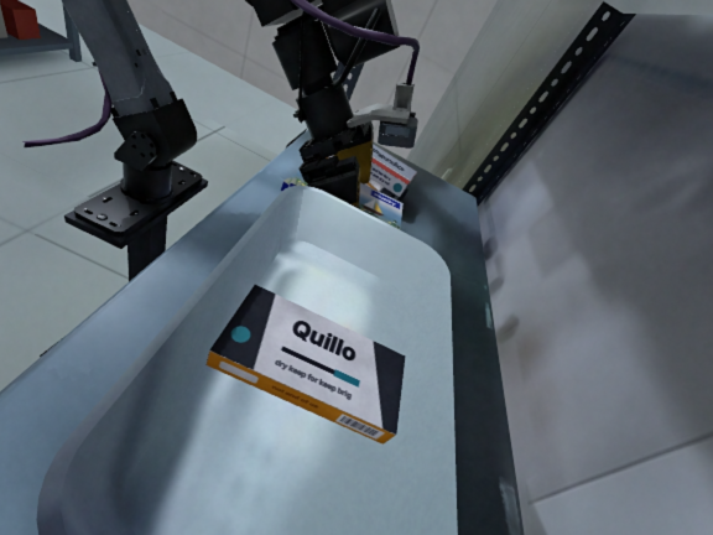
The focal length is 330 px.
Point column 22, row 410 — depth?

18.8 cm

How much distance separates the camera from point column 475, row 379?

35.9 cm

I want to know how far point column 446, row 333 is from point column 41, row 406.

28.7 cm

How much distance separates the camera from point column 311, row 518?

21.0 cm

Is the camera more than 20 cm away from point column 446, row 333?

yes

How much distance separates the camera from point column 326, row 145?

36.4 cm

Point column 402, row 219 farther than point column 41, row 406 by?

33.9 cm

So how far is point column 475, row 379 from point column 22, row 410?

36.8 cm

